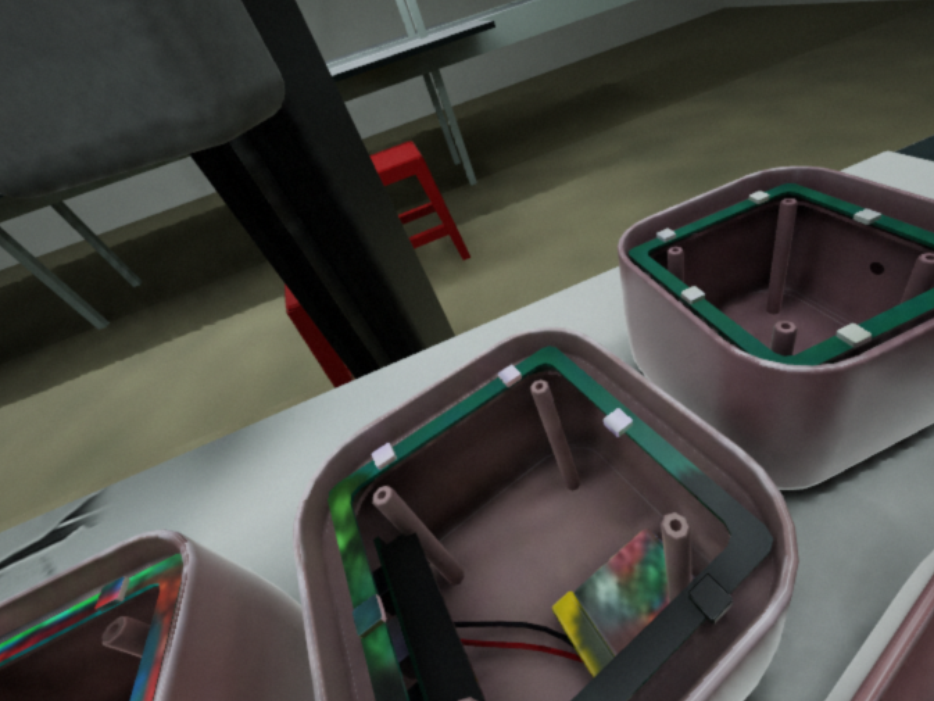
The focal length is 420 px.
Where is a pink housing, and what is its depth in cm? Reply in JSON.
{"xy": [791, 344], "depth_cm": 10.6}
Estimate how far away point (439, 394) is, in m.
0.12
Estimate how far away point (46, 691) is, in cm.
11.3
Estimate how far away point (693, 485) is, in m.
0.08
